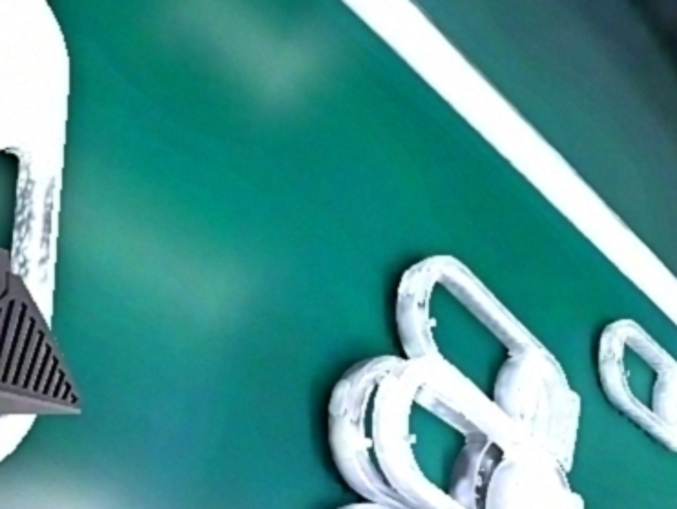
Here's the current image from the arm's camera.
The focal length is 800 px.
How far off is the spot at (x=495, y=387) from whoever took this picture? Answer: 44.7 cm
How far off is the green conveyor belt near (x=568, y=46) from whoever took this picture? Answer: 60.9 cm
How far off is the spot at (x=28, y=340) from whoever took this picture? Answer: 17.3 cm
